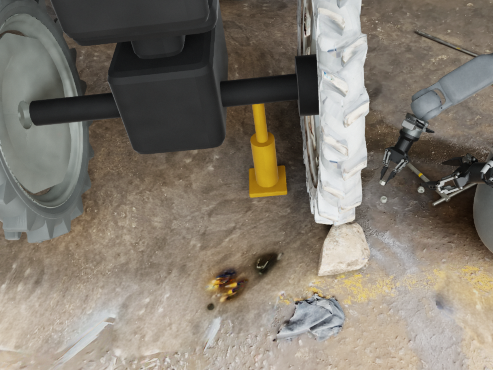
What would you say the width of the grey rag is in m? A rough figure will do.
0.1 m.
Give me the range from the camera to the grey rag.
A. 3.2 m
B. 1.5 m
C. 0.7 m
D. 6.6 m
B
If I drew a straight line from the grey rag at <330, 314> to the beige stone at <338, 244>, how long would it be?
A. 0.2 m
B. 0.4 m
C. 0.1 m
A
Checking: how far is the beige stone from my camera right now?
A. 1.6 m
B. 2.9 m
A
